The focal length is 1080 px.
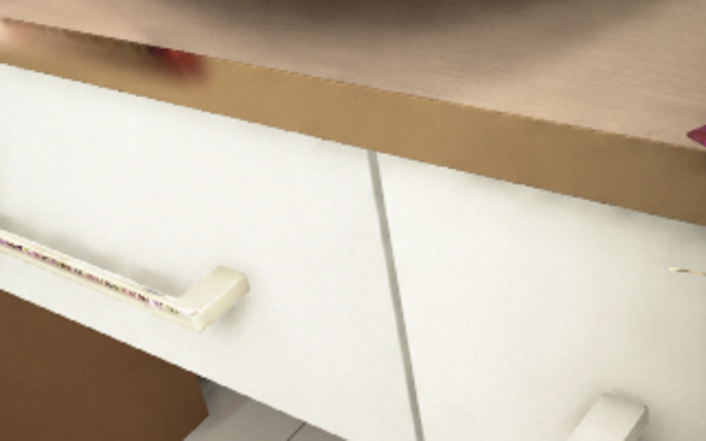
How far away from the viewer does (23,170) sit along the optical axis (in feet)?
1.83

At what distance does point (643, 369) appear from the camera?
36.5 centimetres

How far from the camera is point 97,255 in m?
0.56

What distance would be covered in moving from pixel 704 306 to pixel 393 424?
0.18 meters

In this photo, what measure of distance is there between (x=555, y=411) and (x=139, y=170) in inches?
8.44

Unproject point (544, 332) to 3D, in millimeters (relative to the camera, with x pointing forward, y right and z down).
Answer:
(384, 68, 40)

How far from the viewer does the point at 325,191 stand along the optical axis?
0.42 m

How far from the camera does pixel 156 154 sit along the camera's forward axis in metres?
0.47

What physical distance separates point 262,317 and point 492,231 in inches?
6.09

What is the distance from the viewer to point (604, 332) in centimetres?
36.7

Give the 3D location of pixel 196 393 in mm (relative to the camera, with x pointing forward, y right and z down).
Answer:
(1520, -224, 247)

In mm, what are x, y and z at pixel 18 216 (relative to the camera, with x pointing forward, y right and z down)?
(590, -185, -2)

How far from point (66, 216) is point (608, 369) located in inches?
11.90

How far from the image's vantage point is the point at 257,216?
452 mm

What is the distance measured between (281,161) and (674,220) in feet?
0.52

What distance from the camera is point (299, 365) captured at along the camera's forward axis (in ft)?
1.63

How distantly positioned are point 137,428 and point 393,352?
3.491 ft

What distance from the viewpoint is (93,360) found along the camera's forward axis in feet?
4.42
